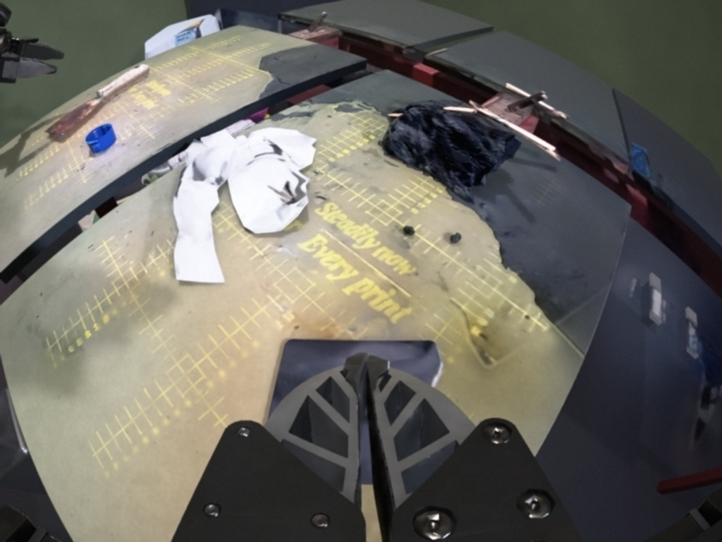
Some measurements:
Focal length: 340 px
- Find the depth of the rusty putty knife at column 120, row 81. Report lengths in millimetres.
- 420 millimetres
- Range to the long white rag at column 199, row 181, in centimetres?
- 28.9 centimetres
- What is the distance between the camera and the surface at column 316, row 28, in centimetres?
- 60.5 centimetres
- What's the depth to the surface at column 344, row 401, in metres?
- 0.082 metres
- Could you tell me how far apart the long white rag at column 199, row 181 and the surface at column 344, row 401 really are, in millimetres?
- 279 millimetres
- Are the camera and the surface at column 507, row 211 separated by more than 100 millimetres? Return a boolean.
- true
